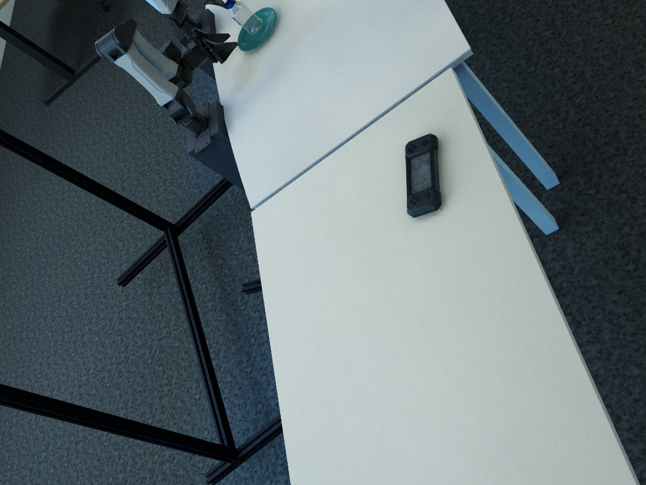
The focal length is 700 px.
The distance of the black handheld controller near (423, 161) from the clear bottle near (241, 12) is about 96 centimeters.
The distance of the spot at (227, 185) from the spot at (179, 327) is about 68 centimeters.
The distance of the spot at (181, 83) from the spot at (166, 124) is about 184 centimeters.
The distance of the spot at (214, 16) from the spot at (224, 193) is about 100 centimeters.
